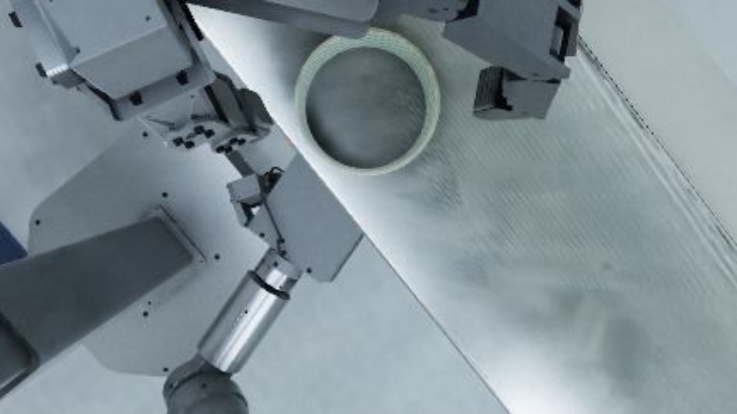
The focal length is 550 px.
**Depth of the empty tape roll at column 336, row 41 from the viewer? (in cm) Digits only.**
30.8

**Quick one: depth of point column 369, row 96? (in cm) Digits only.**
34.7

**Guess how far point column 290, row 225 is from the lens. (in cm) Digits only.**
52.4

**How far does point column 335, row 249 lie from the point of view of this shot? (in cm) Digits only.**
51.3

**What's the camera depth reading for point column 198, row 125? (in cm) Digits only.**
19.3

